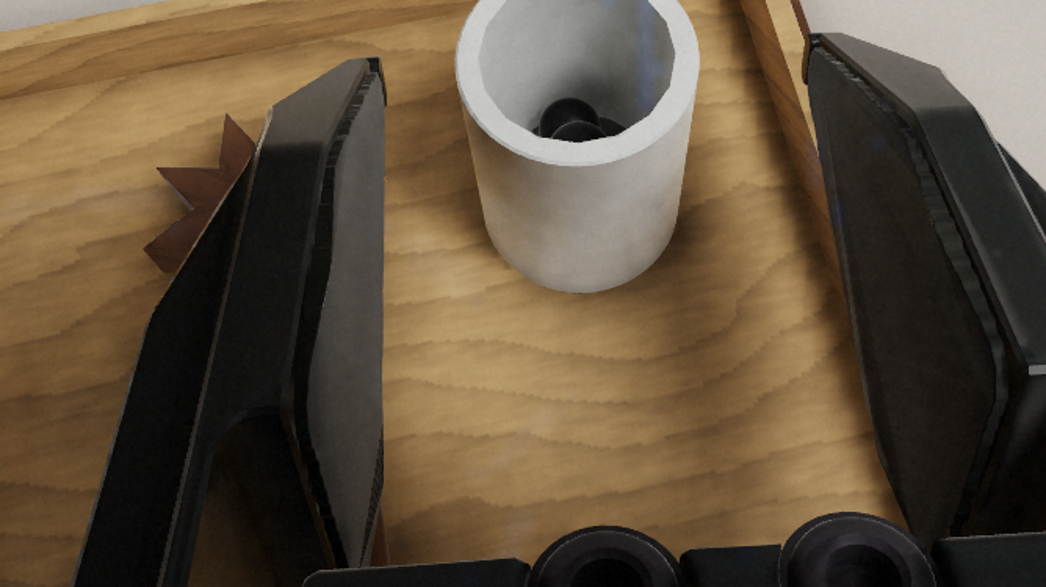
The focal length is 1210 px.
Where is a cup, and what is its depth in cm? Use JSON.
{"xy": [638, 72], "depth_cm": 13.4}
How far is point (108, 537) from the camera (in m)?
0.076
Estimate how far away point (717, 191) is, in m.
0.149
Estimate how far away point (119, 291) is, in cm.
14.6
